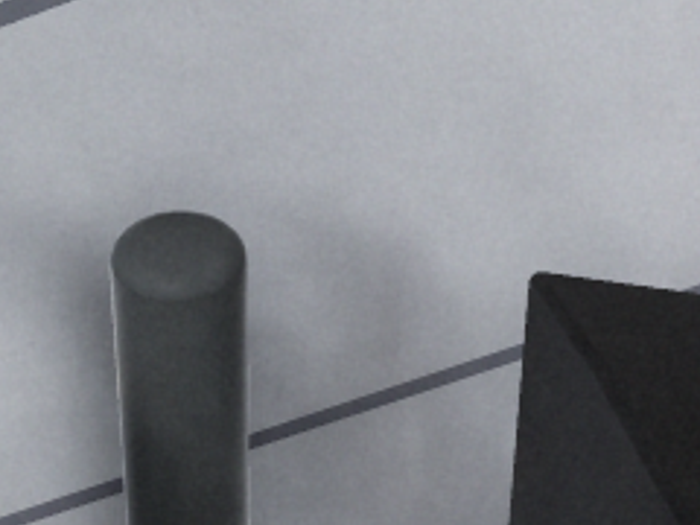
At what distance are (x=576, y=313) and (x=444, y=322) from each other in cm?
3.5

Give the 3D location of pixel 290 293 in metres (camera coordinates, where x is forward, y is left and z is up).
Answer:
(0.107, 0.004, -0.002)

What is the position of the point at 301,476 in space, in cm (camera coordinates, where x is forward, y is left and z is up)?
(11.8, 0.3, -1.4)

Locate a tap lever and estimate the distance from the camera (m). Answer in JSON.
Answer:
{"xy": [193, 497], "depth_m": 0.089}

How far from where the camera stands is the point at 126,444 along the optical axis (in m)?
0.089

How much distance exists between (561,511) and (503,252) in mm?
32

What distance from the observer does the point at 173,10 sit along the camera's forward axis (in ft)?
0.303

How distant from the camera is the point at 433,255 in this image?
0.107 metres

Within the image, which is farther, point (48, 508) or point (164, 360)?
point (48, 508)

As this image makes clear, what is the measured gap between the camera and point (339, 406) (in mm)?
114

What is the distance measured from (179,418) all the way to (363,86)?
0.075 ft

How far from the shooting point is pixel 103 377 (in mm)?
109

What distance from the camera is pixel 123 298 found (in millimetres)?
83

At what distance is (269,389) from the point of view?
4.41 inches

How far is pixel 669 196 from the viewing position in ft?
0.351

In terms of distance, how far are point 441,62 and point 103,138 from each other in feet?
0.063
